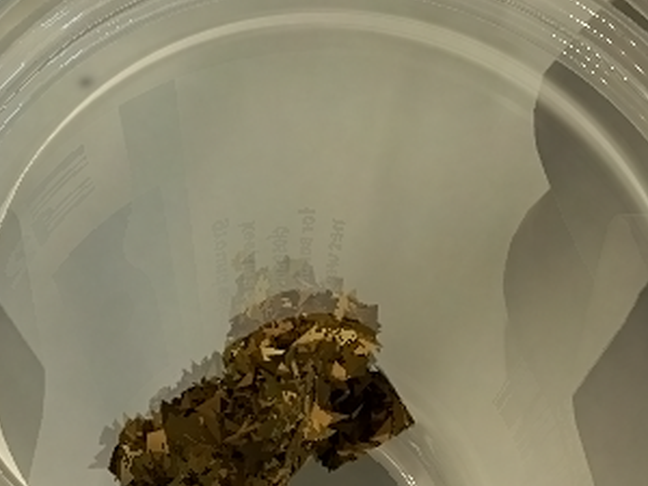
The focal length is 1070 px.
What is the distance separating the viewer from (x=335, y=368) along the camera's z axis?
0.382ft

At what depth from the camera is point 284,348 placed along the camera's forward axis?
0.389 ft

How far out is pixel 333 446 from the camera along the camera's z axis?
0.422 ft

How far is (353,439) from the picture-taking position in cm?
12.7
